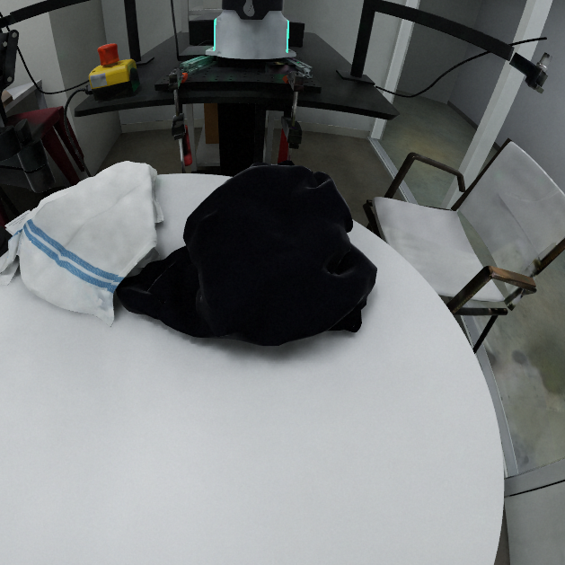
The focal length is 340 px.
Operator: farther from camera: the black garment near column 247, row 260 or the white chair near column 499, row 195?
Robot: white chair
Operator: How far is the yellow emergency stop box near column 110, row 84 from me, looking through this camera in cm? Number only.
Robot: 50.4
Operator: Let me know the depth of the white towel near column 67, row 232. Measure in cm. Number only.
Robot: 40.6
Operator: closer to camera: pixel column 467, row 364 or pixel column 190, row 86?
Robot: pixel column 467, row 364
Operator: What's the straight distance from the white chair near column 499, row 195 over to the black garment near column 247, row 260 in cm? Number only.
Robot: 104.2
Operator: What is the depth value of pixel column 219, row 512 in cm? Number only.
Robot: 24.8
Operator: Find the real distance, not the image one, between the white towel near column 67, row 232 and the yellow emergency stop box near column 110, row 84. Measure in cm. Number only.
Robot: 31.6
